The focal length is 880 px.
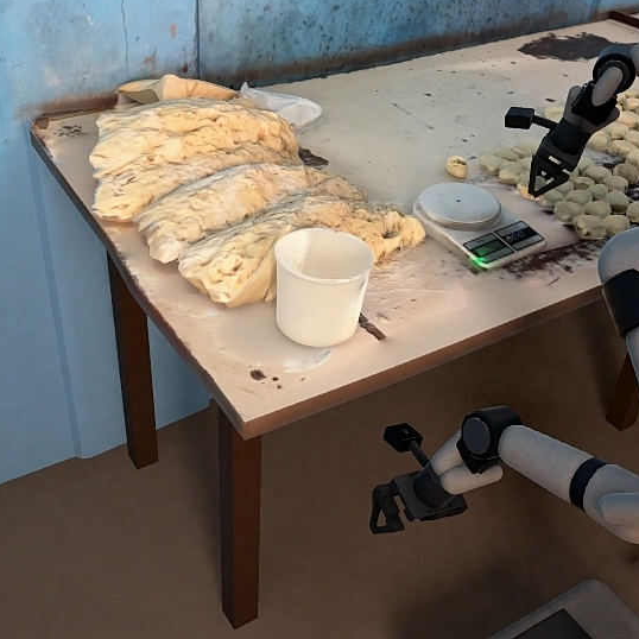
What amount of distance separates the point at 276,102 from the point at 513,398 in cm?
121.9

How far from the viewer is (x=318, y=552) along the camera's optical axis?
210.8 centimetres

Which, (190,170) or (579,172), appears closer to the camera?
(190,170)

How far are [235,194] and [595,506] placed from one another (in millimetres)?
747

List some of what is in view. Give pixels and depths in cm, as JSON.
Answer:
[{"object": "white plastic tub", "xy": [307, 298], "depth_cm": 122.1}, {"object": "dough log", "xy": [223, 274], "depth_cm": 130.8}, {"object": "white digital kitchen scale", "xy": [473, 214], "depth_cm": 151.2}]

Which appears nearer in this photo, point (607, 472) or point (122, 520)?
point (607, 472)

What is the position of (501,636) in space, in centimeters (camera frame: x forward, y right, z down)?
(173.6, 35.6, 61.8)

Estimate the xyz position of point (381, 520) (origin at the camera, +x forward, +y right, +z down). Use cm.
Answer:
(219.3, 15.4, 49.7)

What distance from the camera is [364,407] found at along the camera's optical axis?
2.505 metres

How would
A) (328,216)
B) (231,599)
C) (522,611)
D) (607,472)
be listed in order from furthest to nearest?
(522,611) > (231,599) > (328,216) > (607,472)

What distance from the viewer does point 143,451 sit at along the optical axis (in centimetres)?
225.3

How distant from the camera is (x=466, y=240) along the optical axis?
1475mm

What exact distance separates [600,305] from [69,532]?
1.834 metres

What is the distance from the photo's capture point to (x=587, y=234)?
1.531 meters

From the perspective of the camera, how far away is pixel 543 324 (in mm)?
2854

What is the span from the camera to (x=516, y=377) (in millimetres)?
2645

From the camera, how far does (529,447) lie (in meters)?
1.075

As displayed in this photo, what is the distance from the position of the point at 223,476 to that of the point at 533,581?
2.785 feet
